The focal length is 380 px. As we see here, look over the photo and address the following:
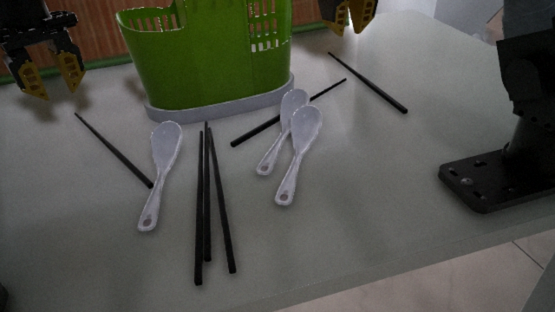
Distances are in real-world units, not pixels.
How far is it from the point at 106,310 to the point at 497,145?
0.45m

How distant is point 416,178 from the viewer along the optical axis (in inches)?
16.40

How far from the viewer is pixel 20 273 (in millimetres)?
345

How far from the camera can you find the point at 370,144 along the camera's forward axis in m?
0.47

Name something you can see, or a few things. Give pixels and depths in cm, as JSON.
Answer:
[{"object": "green cutlery caddy", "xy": [197, 74], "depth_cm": 50.0}, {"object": "white caddy drip tray", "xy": [231, 106], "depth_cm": 53.6}, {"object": "white spoon", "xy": [270, 159], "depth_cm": 44.8}, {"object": "black chopstick", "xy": [138, 173], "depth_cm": 44.1}]

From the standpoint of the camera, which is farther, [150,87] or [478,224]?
[150,87]

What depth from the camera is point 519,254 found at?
1.18m

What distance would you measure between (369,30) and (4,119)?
676 mm

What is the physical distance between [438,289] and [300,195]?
0.88 m

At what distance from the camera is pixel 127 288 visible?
1.068 ft

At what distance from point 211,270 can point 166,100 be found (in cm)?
27.0

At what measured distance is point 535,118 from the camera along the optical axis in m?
0.36

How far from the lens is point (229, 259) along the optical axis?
1.100 ft

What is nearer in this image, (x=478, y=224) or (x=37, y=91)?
(x=478, y=224)

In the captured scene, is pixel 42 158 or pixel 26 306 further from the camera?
pixel 42 158

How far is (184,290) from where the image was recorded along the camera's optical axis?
1.051 ft

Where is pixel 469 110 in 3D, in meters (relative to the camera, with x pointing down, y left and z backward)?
(-0.062, -0.263, -0.524)

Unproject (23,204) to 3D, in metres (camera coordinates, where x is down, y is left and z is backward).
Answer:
(0.053, 0.279, -0.420)
